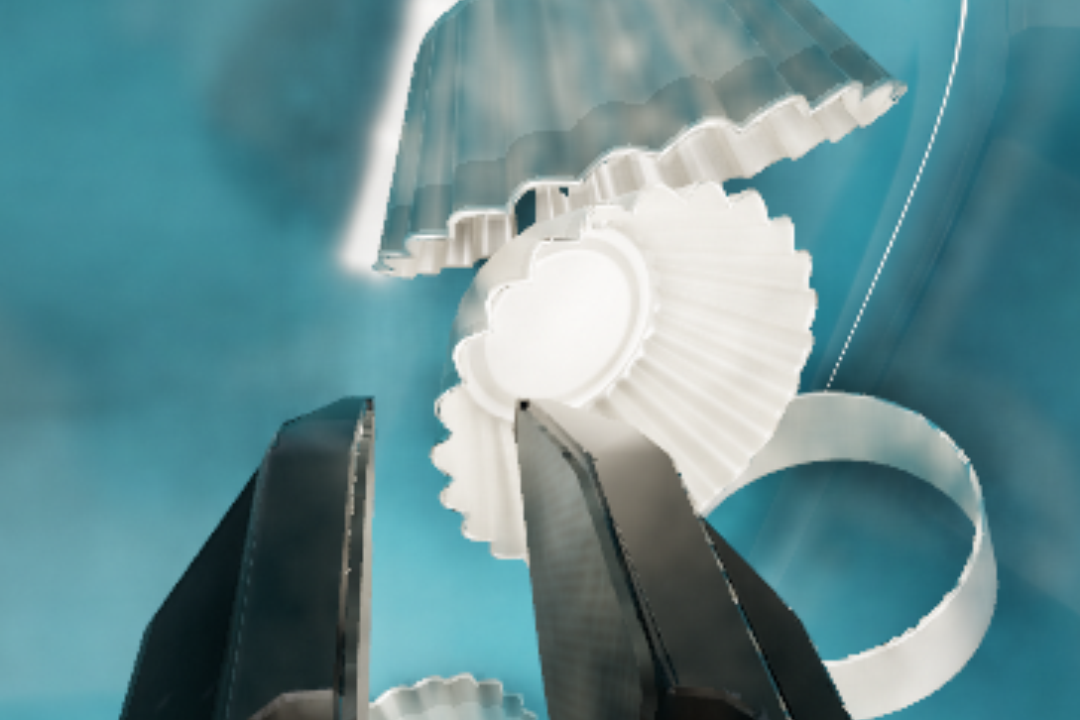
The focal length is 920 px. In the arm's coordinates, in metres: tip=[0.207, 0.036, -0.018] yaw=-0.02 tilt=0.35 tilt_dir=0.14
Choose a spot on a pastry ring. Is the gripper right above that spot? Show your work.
Pastry ring: at (944, 465)
Where the gripper would land: (392, 352)
Error right in the image ≈ 0.076 m
Error up in the image ≈ -0.018 m
Image right, in the arm's axes = (cos(yaw), sin(yaw)) = (cos(-0.02), sin(-0.02)) = (1.000, -0.020)
Image up, in the arm's axes = (-sin(yaw), cos(yaw)) = (0.020, 1.000)
Move = error right · image right + error up · image up = 0.076 · (1.000, -0.020) + (-0.018) · (0.020, 1.000) = (0.076, -0.020) m
Goal = tip + move = (0.207, 0.036) + (0.076, -0.020) = (0.283, 0.016) m
Length of the move = √(0.076² + (-0.020)²) = 0.079 m
Lined up (within 0.02 m)? 0.079 ≥ 0.02, so no
